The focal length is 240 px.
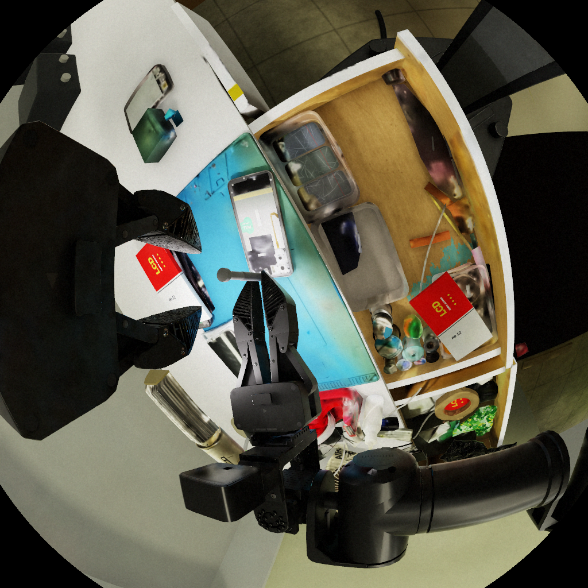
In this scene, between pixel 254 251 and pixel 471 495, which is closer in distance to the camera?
pixel 471 495

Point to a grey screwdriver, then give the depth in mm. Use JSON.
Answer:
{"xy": [224, 277], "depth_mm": 210}

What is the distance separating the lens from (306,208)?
14.87 inches

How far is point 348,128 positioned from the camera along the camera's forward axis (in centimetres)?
31.2

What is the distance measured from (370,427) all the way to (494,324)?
0.30m

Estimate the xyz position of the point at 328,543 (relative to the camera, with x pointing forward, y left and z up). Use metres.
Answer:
(0.168, -0.040, -0.285)

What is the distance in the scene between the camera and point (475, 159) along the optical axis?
0.21 metres

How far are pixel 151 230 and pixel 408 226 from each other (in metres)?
0.38

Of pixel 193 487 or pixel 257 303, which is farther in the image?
pixel 257 303

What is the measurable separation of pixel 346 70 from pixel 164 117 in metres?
0.29

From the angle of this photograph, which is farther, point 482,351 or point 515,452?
point 482,351

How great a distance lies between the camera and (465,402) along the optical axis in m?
0.48

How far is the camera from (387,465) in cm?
15.9

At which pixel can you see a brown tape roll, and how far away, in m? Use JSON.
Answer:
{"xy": [452, 414], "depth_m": 0.497}

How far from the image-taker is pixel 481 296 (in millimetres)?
341

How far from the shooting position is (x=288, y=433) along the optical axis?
0.683 feet

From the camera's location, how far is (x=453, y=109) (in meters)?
0.19

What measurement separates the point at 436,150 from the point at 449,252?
176 mm

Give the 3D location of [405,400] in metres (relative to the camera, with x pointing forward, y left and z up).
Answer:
(0.463, -0.249, -0.238)
